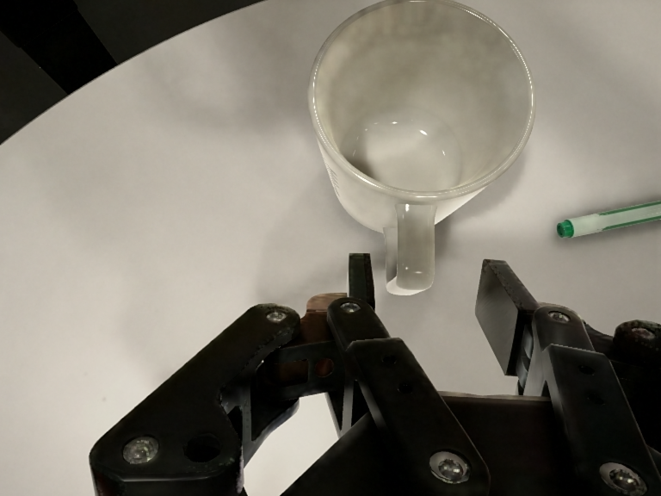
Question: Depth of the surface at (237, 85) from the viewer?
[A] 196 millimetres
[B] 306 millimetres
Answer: B

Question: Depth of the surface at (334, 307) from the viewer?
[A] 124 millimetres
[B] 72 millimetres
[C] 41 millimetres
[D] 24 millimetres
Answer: A

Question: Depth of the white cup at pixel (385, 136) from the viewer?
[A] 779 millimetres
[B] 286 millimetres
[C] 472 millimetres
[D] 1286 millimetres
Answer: B

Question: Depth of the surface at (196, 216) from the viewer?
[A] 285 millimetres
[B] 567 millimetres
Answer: A

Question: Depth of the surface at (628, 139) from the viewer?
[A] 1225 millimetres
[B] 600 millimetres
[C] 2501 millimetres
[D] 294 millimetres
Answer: D

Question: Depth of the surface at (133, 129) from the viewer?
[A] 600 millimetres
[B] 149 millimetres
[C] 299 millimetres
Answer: C

